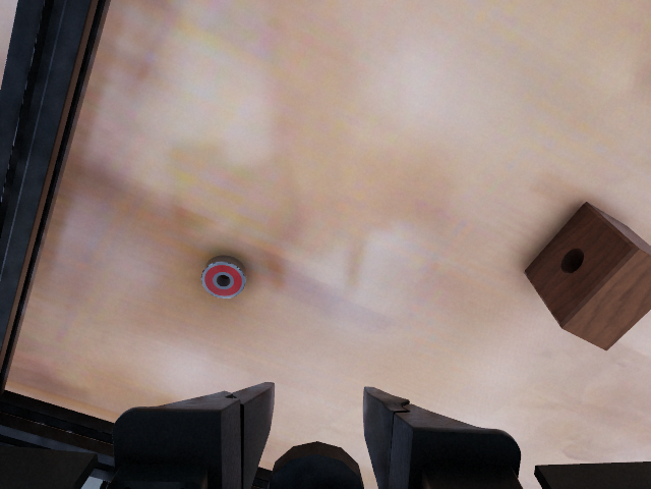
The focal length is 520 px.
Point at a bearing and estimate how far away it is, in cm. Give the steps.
Position in the image: (224, 264)
Edges: (202, 271), (245, 282)
Span in pixels = sqrt((245 - 202)^2 + (282 - 271)^2) = 44 px
Real span: about 1.9 cm
Distance = focal length * real span / span in pixels = 520 * 1.9 / 44 = 22.5 cm
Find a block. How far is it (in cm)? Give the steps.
Position in the image: (606, 303)
Edges: (552, 239), (641, 318)
Span in pixels = sqrt((641 - 552)^2 + (318 - 239)^2) = 119 px
Real span: about 4.5 cm
Distance = focal length * real span / span in pixels = 520 * 4.5 / 119 = 19.7 cm
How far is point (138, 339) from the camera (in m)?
0.245
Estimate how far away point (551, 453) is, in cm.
29.3
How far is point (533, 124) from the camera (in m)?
0.199
